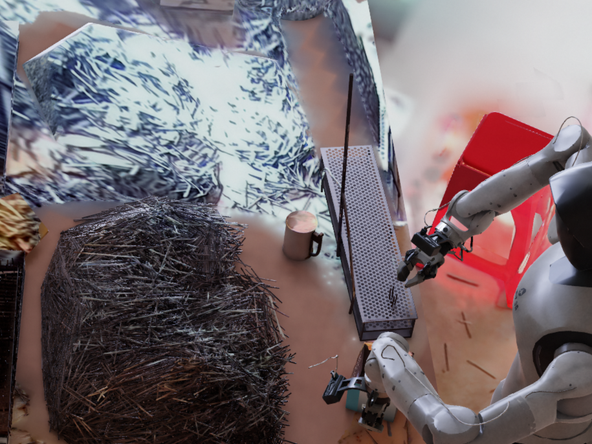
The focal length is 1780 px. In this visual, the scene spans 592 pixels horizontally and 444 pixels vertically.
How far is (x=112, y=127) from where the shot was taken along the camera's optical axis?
491.9cm

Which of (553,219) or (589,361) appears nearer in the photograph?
(589,361)

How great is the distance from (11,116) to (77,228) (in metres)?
0.464

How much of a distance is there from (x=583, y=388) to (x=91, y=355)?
1263 millimetres

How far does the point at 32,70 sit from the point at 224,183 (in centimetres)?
66.5

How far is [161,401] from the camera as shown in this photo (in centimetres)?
421.7

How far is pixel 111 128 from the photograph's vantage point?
16.131ft

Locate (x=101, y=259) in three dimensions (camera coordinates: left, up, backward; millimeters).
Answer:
(495, -94, -4534)

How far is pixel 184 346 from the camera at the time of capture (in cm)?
429.6

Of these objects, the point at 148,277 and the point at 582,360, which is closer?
the point at 582,360

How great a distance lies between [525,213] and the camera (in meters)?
5.107

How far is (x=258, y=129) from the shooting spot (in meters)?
4.986

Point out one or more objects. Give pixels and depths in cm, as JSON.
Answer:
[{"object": "long grey perforated panel", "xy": [363, 281], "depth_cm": 455.2}]

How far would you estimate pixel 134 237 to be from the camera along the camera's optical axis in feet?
14.819

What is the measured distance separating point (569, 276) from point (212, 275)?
102.7cm

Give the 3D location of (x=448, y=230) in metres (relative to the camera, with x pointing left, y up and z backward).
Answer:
(-0.377, -0.022, -4.421)

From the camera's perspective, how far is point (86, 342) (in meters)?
4.339

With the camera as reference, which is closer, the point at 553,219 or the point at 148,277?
the point at 553,219
